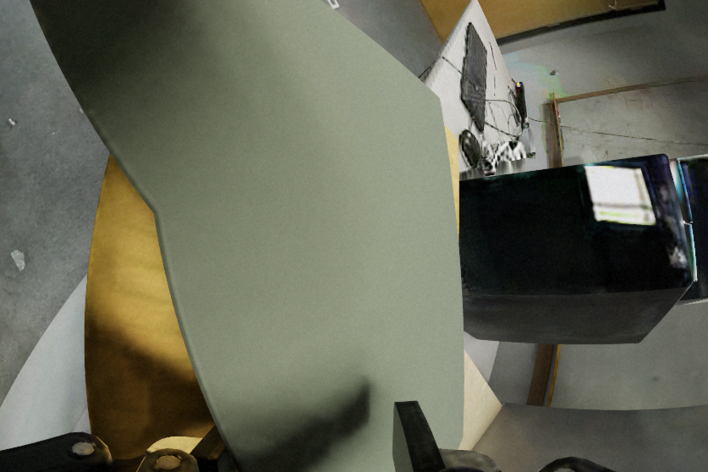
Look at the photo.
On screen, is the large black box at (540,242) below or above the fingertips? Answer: Above
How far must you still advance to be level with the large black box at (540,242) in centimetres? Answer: Roughly 27.7 cm
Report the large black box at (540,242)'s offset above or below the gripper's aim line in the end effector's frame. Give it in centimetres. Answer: Up: 5.7 cm
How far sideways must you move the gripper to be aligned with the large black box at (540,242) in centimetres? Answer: Right: 24.1 cm
